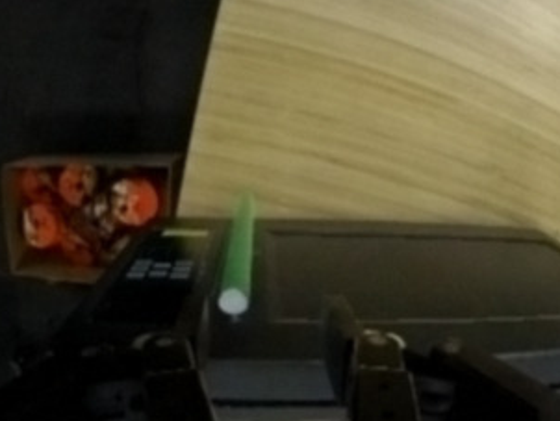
- more distant: the spot at (123, 127) or the spot at (381, 104): The spot at (123, 127).
- sensor-to-spot at (432, 395) distance: 0.10 m.
- the spot at (381, 104)–the spot at (432, 395) distance: 0.35 m.
- est. distance the spot at (12, 2) to the spot at (91, 206): 0.77 m.
- sensor-to-spot at (91, 206) distance: 1.19 m.
- the spot at (12, 2) depth (from camera): 1.11 m.
- the spot at (201, 73) z-depth: 1.23 m.
- distance camera to the spot at (84, 186): 1.18 m.
